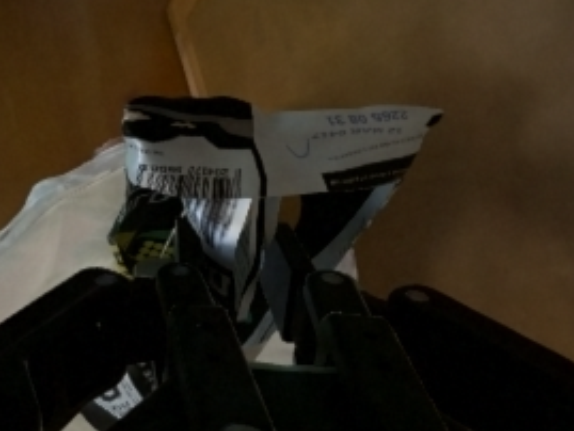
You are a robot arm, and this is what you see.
distance from camera to the spot at (500, 376)? Tell me briefly.
=> Close to 119 millimeters.
Q: distance between the spot at (568, 35) and the spot at (11, 342)? Tell me briefly.
=> Straight line: 312 millimeters.
Can you tell if the spot at (291, 178) is closer to the camera than the spot at (295, 385)?
=> no
What depth does the camera see the spot at (425, 304) at? Tell me briefly.
=> 132 millimeters, roughly.
